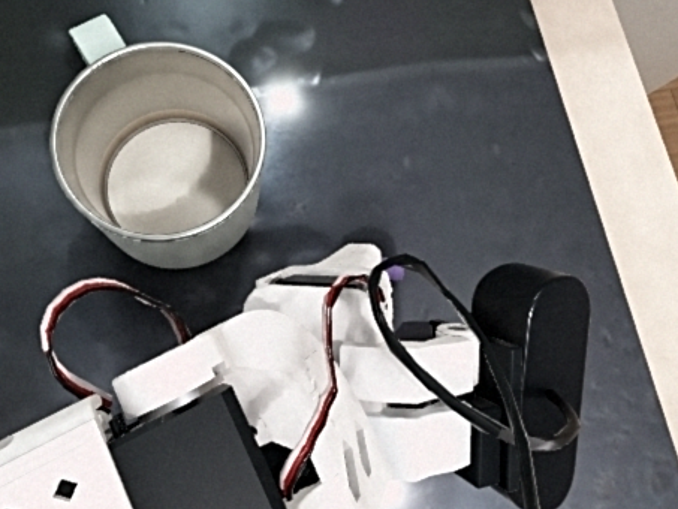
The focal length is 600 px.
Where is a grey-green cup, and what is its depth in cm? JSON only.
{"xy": [168, 111], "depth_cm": 32.5}
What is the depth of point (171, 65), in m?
0.273
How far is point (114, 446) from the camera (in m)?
0.118
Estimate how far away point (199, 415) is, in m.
0.124
